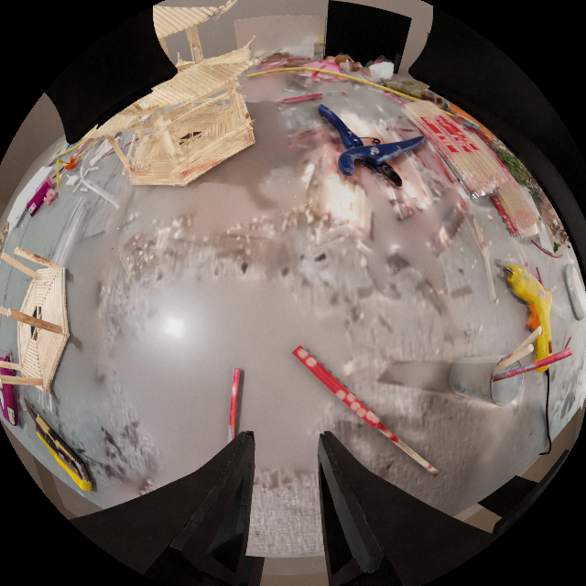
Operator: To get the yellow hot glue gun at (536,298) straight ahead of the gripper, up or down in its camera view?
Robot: up
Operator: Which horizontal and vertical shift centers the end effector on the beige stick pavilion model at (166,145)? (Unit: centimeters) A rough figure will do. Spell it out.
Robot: twelve centimetres to the left and nineteen centimetres up
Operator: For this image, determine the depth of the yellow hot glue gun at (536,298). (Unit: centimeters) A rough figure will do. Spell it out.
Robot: fourteen centimetres
